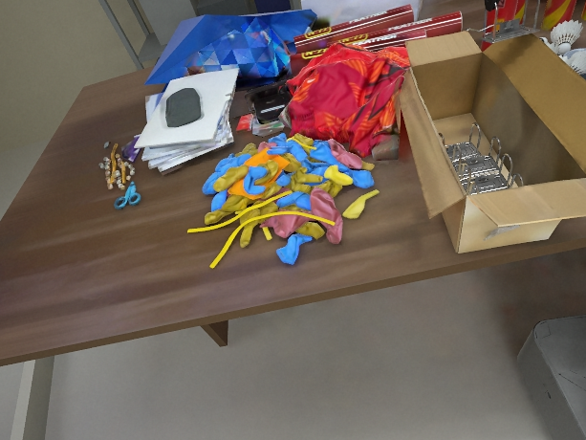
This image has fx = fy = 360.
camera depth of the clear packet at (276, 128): 96.1 centimeters.
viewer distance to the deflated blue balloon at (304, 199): 72.5 centimeters.
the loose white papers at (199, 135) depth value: 90.5 centimeters.
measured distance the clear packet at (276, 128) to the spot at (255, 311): 51.4 centimeters.
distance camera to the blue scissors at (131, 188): 92.9 centimeters.
